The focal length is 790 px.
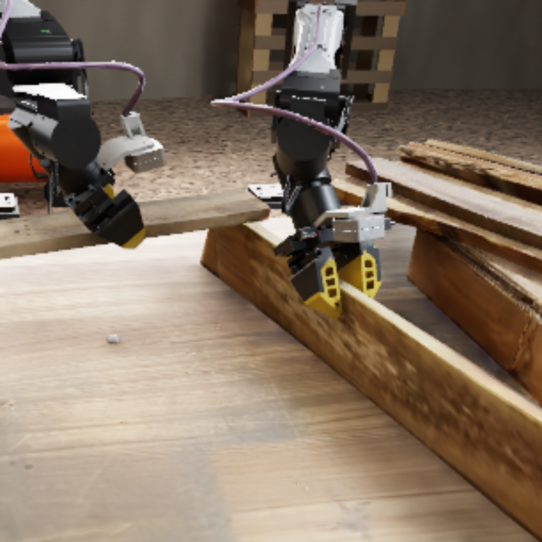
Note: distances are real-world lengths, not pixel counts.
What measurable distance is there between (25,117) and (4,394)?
0.986ft

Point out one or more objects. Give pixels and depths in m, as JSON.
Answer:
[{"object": "long wood strip", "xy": [449, 388], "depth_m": 0.748}]

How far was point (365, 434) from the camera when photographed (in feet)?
2.63

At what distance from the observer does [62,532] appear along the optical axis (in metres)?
0.63

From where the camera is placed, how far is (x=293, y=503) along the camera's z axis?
69.4cm

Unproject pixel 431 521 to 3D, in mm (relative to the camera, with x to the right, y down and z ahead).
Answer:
(141, 221, 690)

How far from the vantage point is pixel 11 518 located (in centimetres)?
64.1

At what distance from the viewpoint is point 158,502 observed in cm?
67.8

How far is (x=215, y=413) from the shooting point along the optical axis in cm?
81.2

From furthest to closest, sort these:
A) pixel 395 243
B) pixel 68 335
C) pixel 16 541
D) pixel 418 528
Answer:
pixel 395 243
pixel 68 335
pixel 418 528
pixel 16 541

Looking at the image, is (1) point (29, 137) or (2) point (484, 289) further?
(2) point (484, 289)

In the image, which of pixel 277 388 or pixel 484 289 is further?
pixel 484 289

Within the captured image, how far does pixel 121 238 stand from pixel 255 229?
184 millimetres

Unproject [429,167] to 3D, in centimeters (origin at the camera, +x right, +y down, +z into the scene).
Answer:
(24.5, -16.0, 126.7)

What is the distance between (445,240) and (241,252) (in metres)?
0.27

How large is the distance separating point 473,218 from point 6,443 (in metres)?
0.64

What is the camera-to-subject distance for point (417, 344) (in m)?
0.78

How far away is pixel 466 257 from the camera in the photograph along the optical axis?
1.02 m
